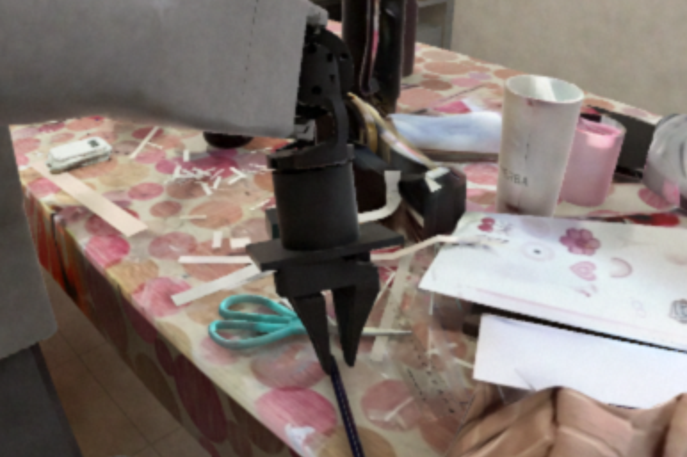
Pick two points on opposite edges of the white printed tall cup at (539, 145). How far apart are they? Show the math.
True span ~ 7.5 cm
Opposite edges: (500, 143), (571, 148)
Span in the image = sqrt((571 - 500)**2 + (148 - 143)**2) = 71 px
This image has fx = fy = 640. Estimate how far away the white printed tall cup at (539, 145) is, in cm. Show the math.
Depth = focal length * true span / span in the image = 640 * 7.5 / 71 = 67.6 cm
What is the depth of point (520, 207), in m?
0.67
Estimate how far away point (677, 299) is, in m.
0.54
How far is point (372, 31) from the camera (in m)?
0.81
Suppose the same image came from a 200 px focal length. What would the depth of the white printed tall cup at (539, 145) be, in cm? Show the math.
Depth = focal length * true span / span in the image = 200 * 7.5 / 71 = 21.1 cm
